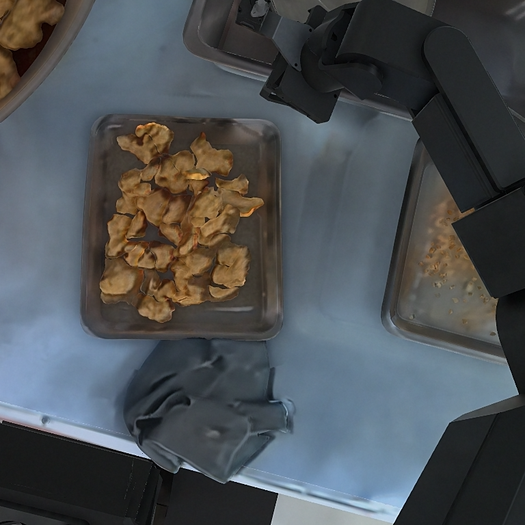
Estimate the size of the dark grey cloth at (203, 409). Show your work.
Real size ≈ 20.1 cm
Endpoints: (123, 407), (287, 412)
Apparent size = √((287 − 123)² + (412 − 407)²) = 164 px
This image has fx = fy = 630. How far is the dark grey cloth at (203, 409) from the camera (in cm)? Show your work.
Depth = focal length × real size ÷ apparent size = 630 × 20.1 ÷ 164 = 77.2 cm
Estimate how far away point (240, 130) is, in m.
0.83
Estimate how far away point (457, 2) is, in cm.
90.8
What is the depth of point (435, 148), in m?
0.58
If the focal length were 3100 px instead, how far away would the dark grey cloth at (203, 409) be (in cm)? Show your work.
Depth = focal length × real size ÷ apparent size = 3100 × 20.1 ÷ 164 = 379.9 cm
